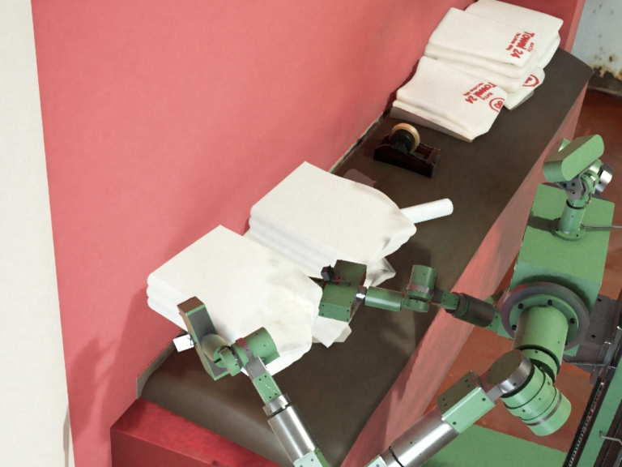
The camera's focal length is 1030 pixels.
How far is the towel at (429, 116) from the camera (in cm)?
344.6
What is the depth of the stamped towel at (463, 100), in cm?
351.5
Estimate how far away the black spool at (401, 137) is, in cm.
317.6
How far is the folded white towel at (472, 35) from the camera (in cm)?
359.4
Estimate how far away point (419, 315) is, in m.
2.73
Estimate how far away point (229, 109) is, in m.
2.35
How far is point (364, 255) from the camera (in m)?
2.50
